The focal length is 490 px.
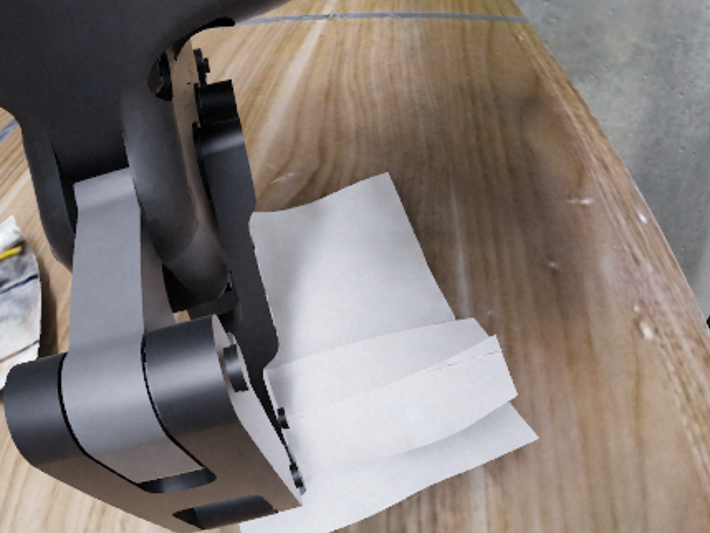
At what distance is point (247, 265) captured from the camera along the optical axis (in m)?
0.086

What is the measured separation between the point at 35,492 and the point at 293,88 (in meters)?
0.300

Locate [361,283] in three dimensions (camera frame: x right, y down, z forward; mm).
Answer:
(3, 7, 200)

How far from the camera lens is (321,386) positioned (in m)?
0.144

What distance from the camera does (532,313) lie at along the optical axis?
187 millimetres

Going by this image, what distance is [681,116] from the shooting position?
71.3 centimetres

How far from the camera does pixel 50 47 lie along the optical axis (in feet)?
0.147

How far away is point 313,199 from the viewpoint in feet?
0.807

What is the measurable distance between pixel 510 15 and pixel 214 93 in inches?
18.74

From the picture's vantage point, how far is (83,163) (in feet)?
0.179

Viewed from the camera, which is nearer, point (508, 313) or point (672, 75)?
point (508, 313)

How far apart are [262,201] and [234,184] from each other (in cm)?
17.0

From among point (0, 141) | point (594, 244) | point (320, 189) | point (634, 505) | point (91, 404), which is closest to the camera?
point (91, 404)

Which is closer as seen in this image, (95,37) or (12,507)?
(95,37)

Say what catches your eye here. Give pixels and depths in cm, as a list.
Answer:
- white rectangular sheet (346, 487): 13.5 cm

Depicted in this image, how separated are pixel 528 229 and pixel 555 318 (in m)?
0.054

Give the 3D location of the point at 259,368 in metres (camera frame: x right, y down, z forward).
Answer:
(-0.019, 0.020, 0.093)

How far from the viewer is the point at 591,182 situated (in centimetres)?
24.6
